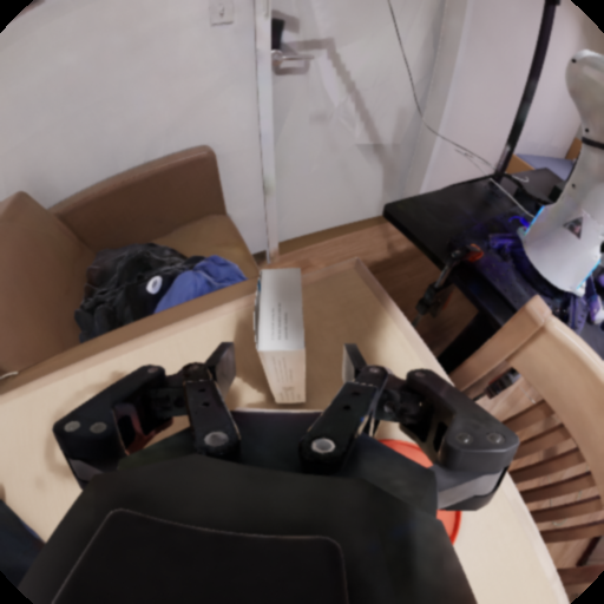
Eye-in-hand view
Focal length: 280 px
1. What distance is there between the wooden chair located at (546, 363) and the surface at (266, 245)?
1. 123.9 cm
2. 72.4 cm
1
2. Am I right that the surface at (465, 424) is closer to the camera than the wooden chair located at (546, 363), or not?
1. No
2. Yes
2
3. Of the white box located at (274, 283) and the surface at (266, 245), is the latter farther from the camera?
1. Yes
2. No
1
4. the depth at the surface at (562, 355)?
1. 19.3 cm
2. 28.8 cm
1
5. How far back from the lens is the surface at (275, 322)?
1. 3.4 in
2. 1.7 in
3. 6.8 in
3
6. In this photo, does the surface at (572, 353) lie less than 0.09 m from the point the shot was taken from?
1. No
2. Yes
1
